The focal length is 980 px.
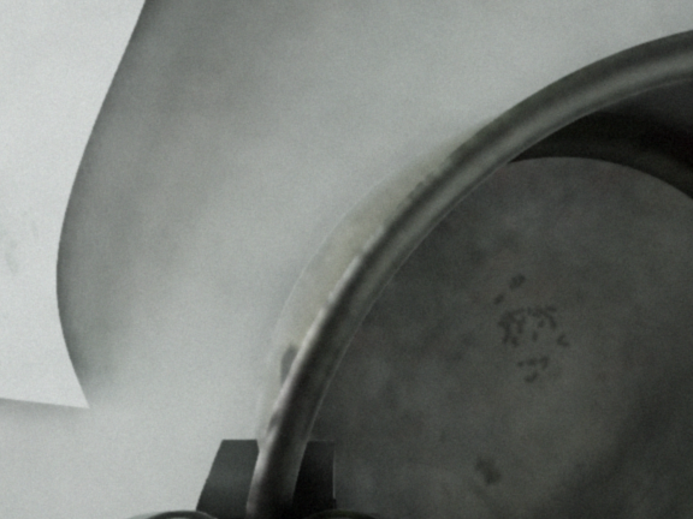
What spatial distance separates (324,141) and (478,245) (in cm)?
4.0

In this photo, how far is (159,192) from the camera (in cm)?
20.4

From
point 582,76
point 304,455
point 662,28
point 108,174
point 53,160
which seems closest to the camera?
point 582,76

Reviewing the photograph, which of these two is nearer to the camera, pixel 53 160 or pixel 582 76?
pixel 582 76

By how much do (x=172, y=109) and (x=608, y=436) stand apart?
4.66 inches

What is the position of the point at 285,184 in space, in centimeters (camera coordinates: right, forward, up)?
(-1.3, 21.0, 1.6)

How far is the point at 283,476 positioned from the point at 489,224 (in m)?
0.096

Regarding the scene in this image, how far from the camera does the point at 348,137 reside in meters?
0.212

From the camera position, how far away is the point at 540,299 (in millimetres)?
211

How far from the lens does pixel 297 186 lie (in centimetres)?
21.1

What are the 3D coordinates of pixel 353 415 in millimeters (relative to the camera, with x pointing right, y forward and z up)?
(1, 206, -33)

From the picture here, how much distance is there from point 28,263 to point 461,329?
0.089m

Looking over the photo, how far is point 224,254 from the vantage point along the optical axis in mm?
209

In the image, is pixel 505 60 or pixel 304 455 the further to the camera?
pixel 505 60

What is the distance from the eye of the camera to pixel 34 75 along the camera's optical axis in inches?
6.79

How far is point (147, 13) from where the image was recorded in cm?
19.9

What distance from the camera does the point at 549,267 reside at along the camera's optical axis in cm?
21.1

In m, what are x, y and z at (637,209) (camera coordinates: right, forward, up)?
(0.063, 0.213, 0.011)

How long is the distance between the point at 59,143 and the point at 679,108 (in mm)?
117

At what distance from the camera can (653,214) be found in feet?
0.704

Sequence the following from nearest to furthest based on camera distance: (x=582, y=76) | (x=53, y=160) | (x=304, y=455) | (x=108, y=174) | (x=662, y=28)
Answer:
1. (x=582, y=76)
2. (x=304, y=455)
3. (x=53, y=160)
4. (x=108, y=174)
5. (x=662, y=28)

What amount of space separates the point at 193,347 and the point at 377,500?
0.051 m

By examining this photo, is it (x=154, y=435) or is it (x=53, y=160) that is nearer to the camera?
(x=53, y=160)
